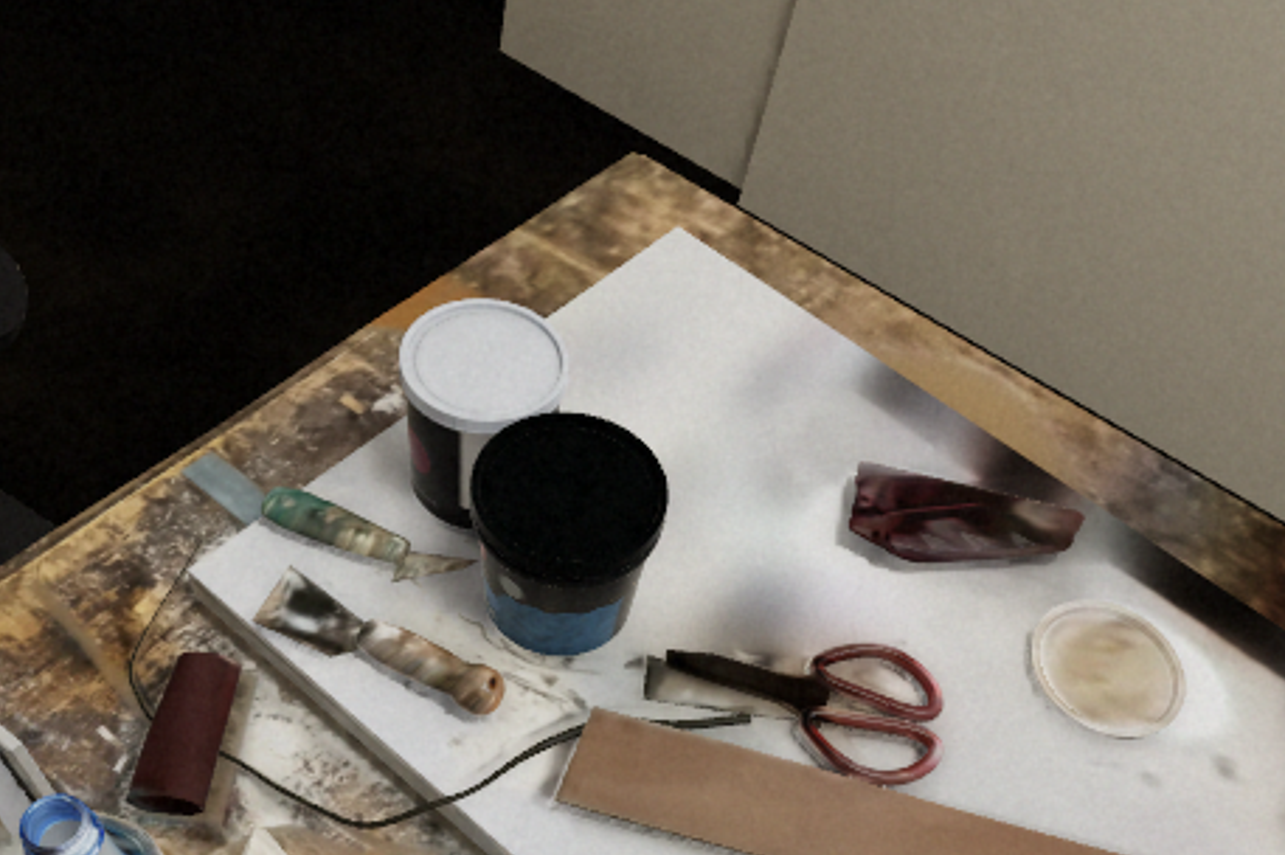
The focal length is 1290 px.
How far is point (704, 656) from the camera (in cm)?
88.7
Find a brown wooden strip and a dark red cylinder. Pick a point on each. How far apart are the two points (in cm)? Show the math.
Brown wooden strip: pixel (861, 850), depth ≈ 82.2 cm
Dark red cylinder: pixel (192, 732), depth ≈ 82.0 cm
Difference in the image plane ≈ 43.2 cm
Depth difference = 82.2 − 82.0 = 0.2 cm
Distance = √(difference in the image plane² + depth difference²) = √(43.2² + 0.2²) = 43.2 cm
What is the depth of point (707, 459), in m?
0.999
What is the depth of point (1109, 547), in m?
1.008
